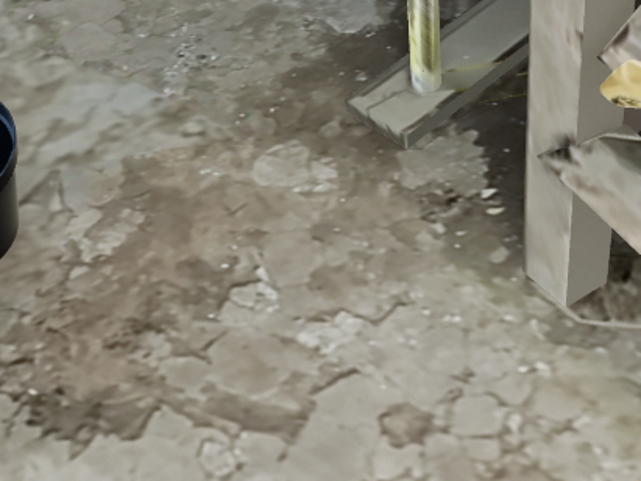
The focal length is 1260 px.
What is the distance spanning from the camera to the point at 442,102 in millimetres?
1044

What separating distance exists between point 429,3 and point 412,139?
11.7 centimetres

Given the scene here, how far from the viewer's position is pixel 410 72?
1069mm

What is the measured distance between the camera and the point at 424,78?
1.036 metres

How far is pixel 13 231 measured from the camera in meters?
0.983

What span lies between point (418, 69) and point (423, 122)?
0.144ft

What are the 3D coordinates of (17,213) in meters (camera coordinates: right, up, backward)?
(-0.231, 0.022, -0.989)

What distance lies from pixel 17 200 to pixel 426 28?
0.346m

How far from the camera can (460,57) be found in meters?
1.078

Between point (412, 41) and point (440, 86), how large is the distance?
0.061 metres

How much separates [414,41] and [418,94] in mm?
57

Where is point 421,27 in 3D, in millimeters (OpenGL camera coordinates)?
(81, 170, -993)

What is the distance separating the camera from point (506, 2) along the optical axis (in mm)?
1122

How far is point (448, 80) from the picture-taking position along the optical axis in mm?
1061

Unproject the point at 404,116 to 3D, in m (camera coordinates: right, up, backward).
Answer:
(0.070, 0.103, -1.036)

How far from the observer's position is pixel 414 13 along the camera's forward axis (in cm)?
98.5

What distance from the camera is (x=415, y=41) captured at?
1.008 meters
